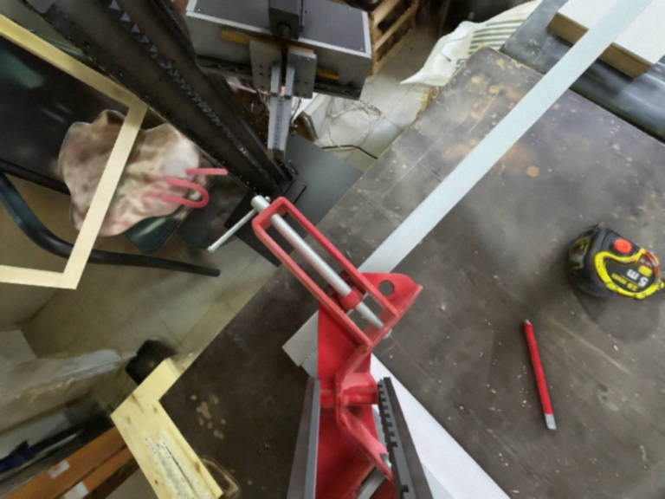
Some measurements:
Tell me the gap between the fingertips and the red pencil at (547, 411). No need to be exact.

10 inches

